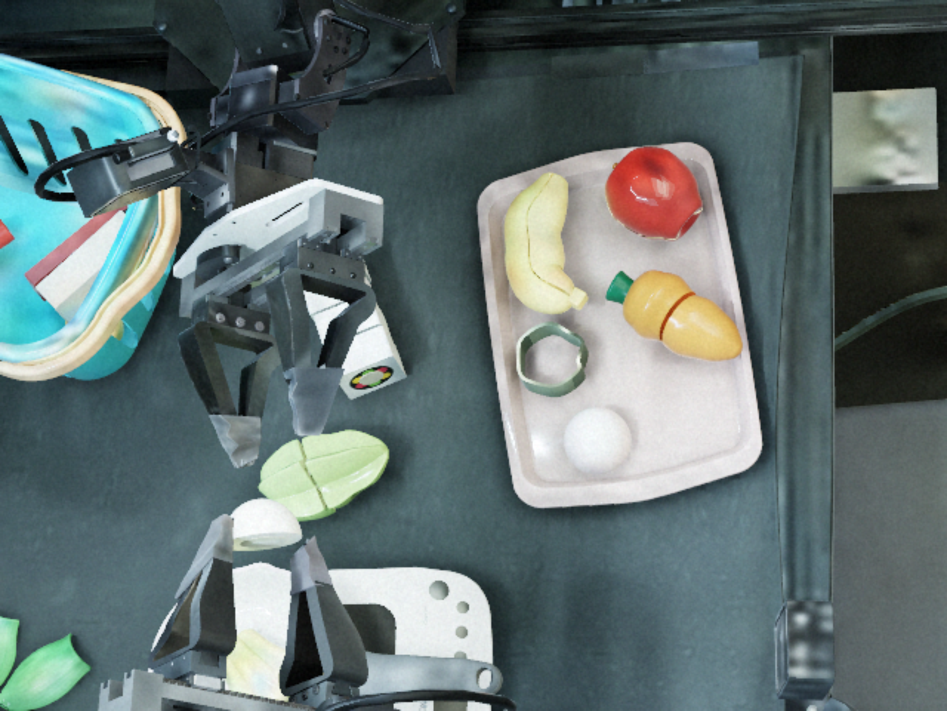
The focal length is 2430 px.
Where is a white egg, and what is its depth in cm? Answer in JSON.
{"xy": [607, 442], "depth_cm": 142.6}
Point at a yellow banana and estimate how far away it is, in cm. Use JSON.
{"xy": [546, 211], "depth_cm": 147.7}
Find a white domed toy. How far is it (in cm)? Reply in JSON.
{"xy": [261, 514], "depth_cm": 119.6}
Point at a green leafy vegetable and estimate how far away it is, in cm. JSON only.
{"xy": [30, 677], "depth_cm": 145.9}
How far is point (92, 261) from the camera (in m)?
1.512
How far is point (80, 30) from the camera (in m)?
1.613
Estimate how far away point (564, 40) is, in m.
1.554
